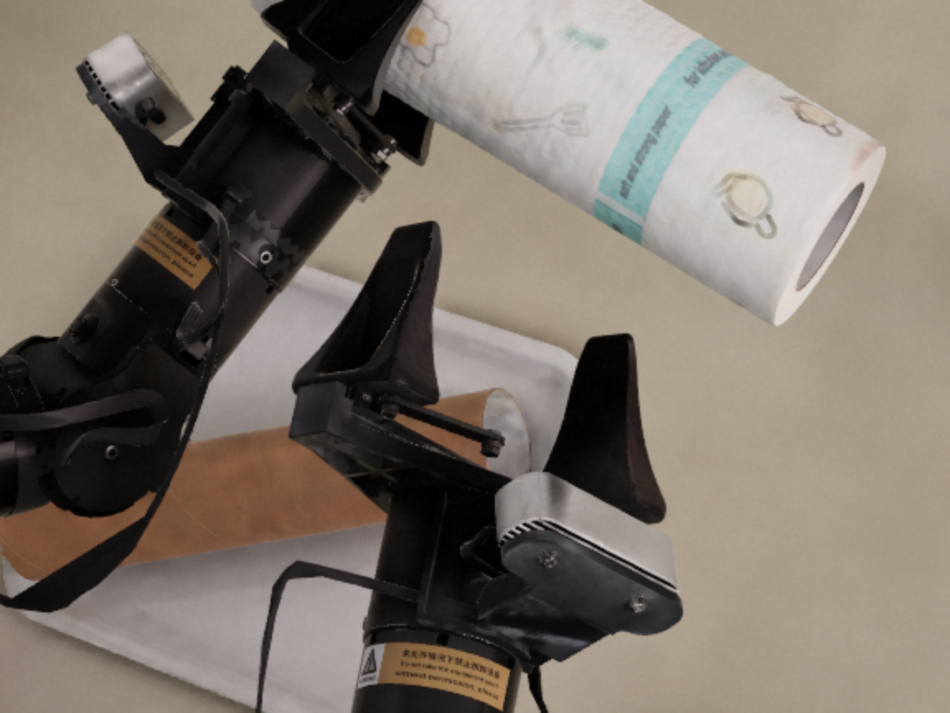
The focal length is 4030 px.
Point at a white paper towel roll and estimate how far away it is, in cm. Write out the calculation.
Location: (629, 116)
Opposite edges: (580, 208), (689, 29)
Apparent span = sqrt((689 - 580)^2 + (208 - 29)^2) = 210 px
True span: about 8.0 cm
Depth = focal length * true span / apparent span = 4030 * 8.0 / 210 = 153.5 cm
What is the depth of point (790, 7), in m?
1.798
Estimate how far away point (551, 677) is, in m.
1.735
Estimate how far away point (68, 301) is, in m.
1.918
